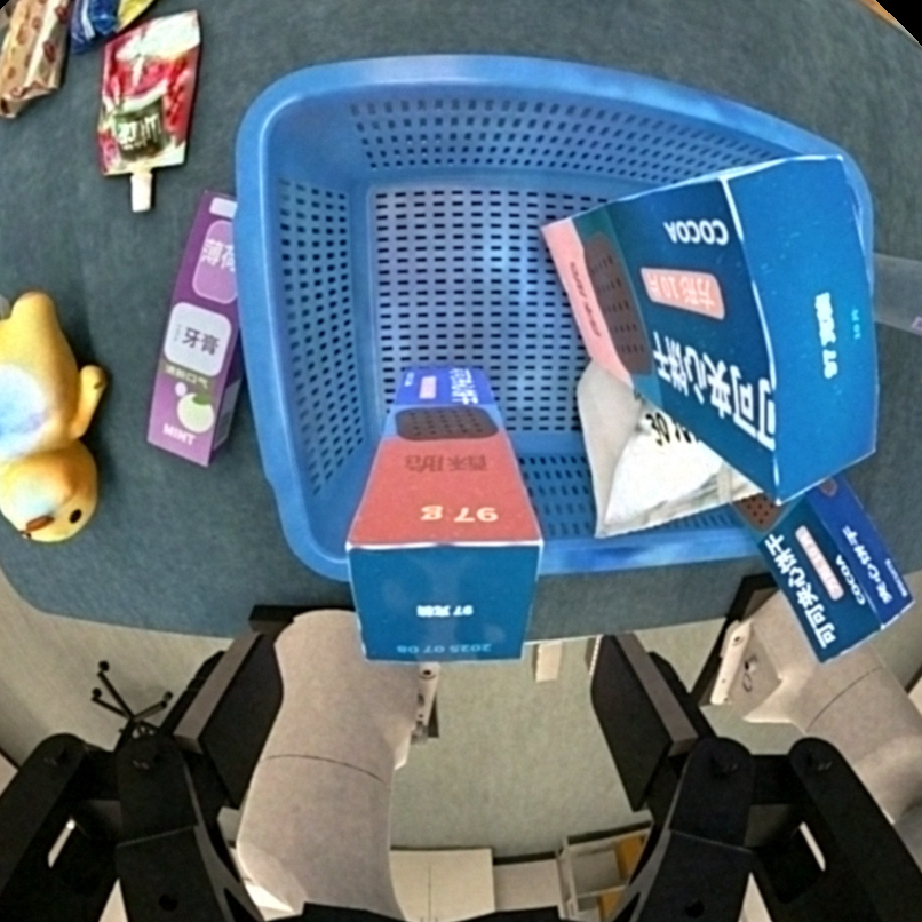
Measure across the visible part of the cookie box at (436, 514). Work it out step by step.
Real size ≈ 5.2 cm
Opposite edges: (355, 516), (533, 513)
Size in the image = √((533 − 355)² + (516 − 513)²) = 178 px
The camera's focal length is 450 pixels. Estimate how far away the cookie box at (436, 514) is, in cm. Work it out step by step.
Depth = focal length × real size / size in the image = 450 × 5.2 / 178 = 13.1 cm
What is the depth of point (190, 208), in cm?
23.9
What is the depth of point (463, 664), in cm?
152.2
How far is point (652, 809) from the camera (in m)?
0.062
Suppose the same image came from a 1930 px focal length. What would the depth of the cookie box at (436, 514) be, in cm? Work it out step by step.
Depth = focal length × real size / size in the image = 1930 × 5.2 / 178 = 56.4 cm
